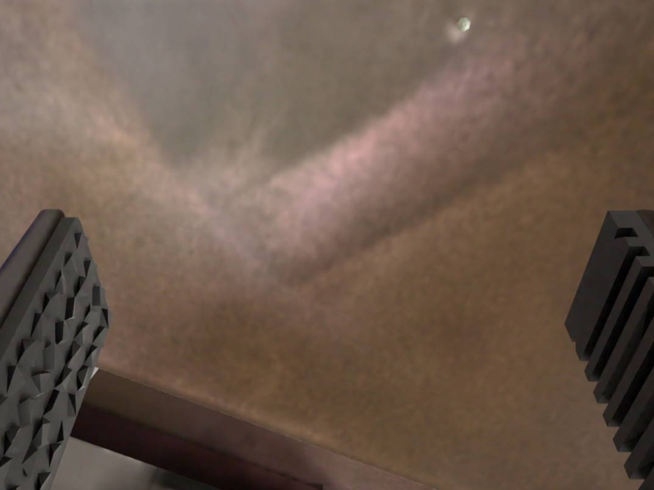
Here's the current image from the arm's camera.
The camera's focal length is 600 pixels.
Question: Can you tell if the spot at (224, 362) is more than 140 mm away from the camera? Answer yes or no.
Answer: yes

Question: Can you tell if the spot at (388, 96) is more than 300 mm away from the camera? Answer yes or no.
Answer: no

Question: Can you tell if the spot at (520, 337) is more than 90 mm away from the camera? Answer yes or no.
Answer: yes

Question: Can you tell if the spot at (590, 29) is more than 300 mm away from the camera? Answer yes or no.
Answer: no

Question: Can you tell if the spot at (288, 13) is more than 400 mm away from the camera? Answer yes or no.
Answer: no

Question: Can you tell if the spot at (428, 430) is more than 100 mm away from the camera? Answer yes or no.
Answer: yes

